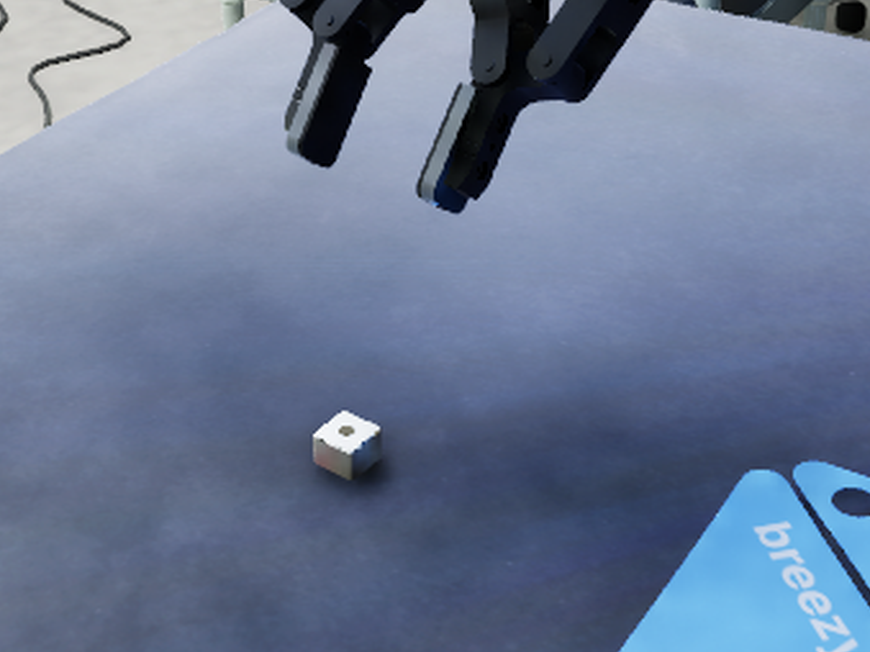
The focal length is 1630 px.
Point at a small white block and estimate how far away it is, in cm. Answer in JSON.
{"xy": [350, 447], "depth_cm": 52.3}
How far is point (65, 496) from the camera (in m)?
0.527
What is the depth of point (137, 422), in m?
0.560
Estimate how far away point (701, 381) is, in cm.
56.7
